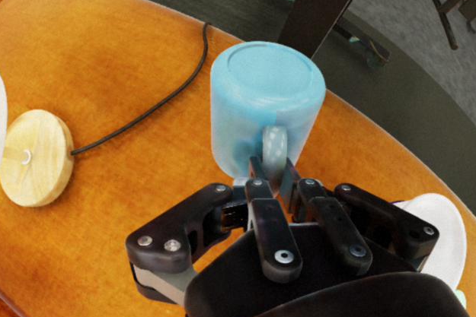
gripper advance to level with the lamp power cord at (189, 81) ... 16.0 centimeters
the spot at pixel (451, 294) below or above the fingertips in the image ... below
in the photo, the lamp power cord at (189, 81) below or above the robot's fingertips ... above
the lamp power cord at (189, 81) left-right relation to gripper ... left
